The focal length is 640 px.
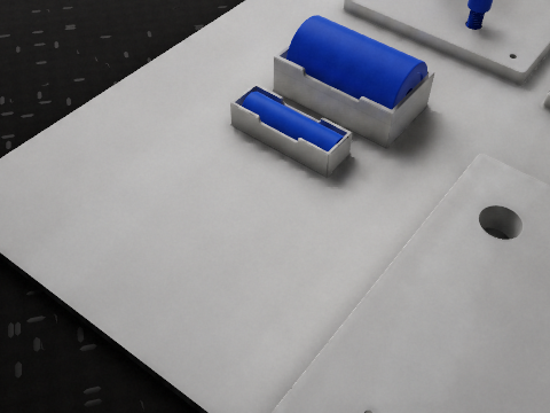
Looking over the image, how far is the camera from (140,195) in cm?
26.9

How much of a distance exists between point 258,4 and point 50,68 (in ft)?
0.390

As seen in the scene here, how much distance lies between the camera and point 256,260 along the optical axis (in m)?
0.247

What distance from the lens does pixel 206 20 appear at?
0.368 metres

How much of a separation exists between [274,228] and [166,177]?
0.177 feet

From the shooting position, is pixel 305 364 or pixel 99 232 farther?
pixel 99 232

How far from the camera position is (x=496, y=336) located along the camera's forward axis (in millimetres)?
210

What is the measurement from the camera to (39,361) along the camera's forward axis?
0.226 metres

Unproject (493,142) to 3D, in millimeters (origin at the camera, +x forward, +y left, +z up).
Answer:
(293, -102, 30)

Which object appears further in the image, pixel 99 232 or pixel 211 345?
pixel 99 232

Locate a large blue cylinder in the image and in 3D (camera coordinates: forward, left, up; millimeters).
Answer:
(378,79), at (278, -45, 55)

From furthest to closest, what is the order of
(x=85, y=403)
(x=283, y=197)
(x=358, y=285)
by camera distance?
(x=283, y=197) > (x=358, y=285) > (x=85, y=403)

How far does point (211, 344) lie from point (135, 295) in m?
0.035

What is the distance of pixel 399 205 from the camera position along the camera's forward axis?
0.266 m

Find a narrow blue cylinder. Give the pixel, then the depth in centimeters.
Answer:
[325,141], 27.3 centimeters

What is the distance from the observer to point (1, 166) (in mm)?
279

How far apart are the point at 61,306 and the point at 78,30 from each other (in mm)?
181

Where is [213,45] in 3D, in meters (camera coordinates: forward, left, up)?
(0.340, 0.032, 0.085)

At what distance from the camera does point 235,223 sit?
0.260 metres
